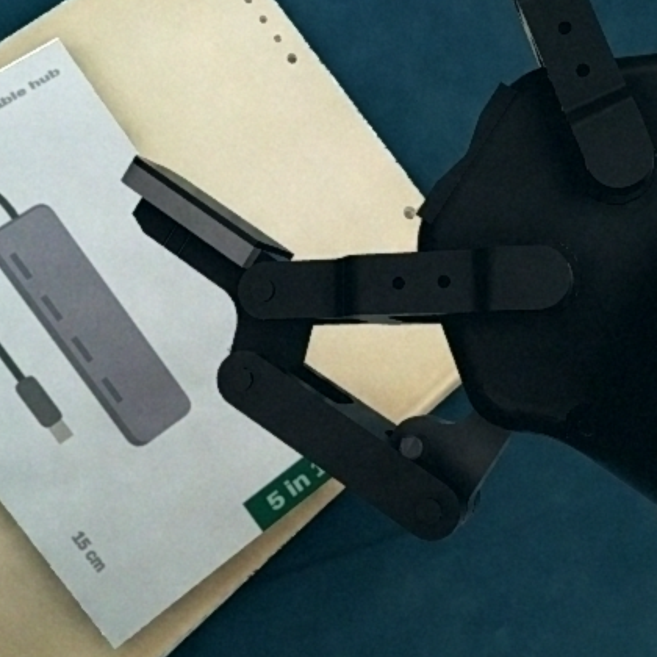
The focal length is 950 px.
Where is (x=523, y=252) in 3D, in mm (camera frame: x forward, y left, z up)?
(176, -36, 14)

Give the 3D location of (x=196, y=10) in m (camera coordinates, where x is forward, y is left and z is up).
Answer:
(0.383, 0.052, 0.126)

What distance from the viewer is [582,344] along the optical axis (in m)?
0.180

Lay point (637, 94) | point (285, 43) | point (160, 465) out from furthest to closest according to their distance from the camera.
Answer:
point (285, 43), point (160, 465), point (637, 94)

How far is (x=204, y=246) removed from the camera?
0.690 feet

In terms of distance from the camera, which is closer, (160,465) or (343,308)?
(343,308)

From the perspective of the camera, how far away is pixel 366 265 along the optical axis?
0.617ft

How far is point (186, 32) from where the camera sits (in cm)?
38.1

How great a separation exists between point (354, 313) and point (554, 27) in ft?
0.217

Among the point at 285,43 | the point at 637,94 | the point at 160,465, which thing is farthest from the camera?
the point at 285,43

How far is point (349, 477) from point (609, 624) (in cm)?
28.6

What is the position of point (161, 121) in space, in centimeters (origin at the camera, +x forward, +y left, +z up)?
(37.6, 6.5, 8.1)

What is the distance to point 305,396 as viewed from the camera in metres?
0.196

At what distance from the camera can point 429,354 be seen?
0.402 meters

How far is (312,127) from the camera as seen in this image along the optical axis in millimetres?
394

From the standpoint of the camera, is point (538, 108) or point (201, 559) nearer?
point (538, 108)

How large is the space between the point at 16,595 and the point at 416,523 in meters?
0.216

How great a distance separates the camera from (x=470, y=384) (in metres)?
0.188

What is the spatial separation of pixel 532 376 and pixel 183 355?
0.196 metres

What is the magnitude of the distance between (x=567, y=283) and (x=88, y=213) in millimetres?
221

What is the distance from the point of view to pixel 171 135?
0.377 metres

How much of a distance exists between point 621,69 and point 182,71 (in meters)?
0.235

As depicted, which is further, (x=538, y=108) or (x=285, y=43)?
(x=285, y=43)
